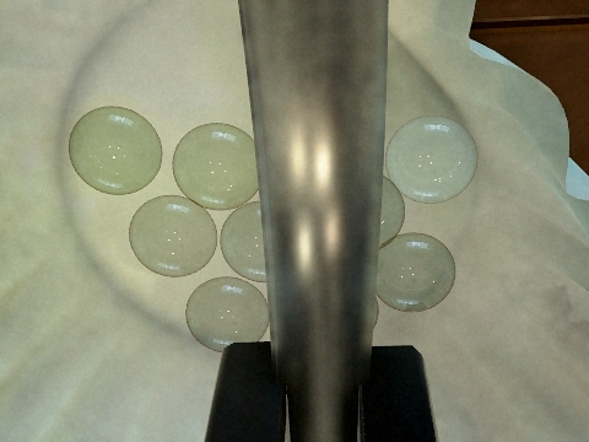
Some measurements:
Q1. Of the surface at [325, 420] and the glass drop near [431, 166], which is a longer way from the camera?
A: the glass drop near [431, 166]
B: the surface at [325, 420]
A1. A

Q2. what is distance of the surface at [86, 368] to the camera
A: 18 cm
B: 38 cm
C: 80 cm
A2. A

Q3. What is the depth separation between the surface at [275, 220] and the surface at [546, 370], the farther of the two?
A: 14 cm
B: 29 cm
C: 10 cm
D: 20 cm
A3. C

Q4. Tell me: the surface at [573, 415] or the surface at [320, 249], which is nearer the camera?
A: the surface at [320, 249]
B: the surface at [573, 415]
A4. A

Q5. Let me know the depth of the surface at [172, 322].
A: 40 cm
B: 19 cm
C: 9 cm
D: 82 cm
A5. B

